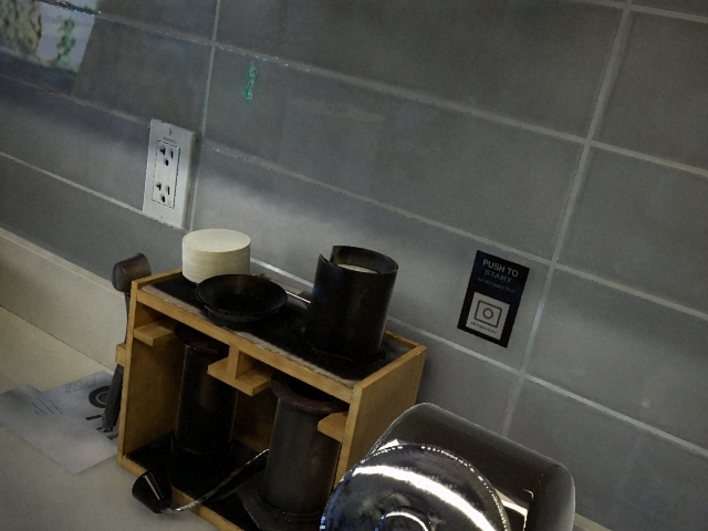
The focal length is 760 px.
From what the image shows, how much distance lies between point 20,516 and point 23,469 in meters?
0.068

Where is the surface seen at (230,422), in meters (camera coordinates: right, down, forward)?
(-0.122, 0.155, 0.747)

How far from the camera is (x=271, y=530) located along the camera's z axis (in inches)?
25.69

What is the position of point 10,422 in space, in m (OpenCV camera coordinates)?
(-0.360, 0.164, 0.793)

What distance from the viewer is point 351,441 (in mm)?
598

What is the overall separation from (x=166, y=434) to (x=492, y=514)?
427 mm

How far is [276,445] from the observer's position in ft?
2.172

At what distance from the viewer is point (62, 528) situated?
0.665 meters

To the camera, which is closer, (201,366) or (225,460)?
(201,366)

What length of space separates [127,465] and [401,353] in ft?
1.001

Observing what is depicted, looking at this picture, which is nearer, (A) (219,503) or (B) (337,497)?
(B) (337,497)

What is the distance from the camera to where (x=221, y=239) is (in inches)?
28.71

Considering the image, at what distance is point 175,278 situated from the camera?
2.402 ft

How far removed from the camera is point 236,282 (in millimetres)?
700

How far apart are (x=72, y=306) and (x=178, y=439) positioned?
30.2 cm

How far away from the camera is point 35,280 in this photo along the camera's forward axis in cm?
98.6

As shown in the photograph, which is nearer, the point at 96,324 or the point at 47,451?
the point at 47,451
